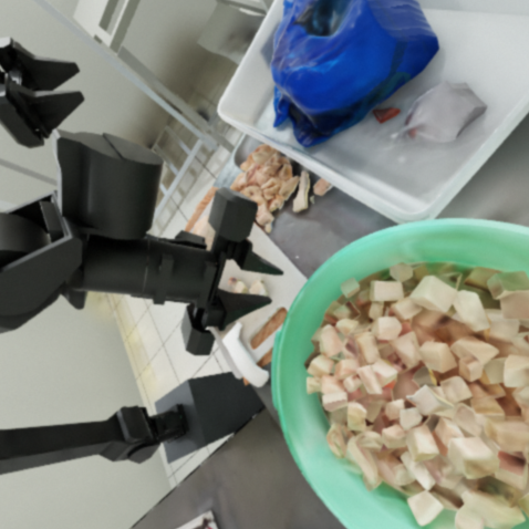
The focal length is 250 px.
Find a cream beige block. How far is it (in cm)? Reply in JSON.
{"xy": [465, 450], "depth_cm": 20.9}
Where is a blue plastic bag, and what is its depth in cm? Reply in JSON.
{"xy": [333, 54], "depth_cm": 33.8}
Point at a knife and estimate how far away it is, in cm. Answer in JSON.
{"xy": [234, 340], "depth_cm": 49.0}
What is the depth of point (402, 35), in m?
0.331
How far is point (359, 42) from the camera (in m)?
0.332
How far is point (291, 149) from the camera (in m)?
0.396
